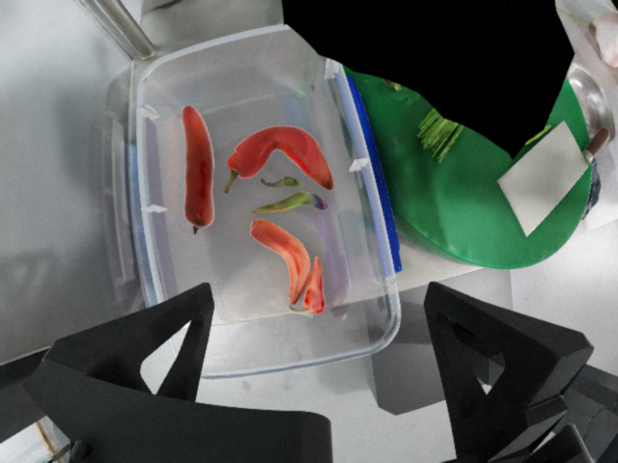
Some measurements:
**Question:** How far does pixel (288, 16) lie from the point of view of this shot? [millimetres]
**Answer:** Around 13 mm.

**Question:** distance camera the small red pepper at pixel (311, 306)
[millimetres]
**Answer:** Around 331 mm.

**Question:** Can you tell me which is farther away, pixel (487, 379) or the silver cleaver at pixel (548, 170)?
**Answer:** Pixel (487, 379).

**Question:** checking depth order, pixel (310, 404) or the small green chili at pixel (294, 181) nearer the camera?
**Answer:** The small green chili at pixel (294, 181).

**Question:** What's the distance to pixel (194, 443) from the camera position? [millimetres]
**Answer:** Around 36 mm.

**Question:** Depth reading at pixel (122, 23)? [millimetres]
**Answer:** Around 280 mm.

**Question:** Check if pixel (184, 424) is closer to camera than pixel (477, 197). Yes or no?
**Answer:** Yes.

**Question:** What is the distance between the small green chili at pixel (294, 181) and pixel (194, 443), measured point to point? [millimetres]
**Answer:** Around 331 mm.

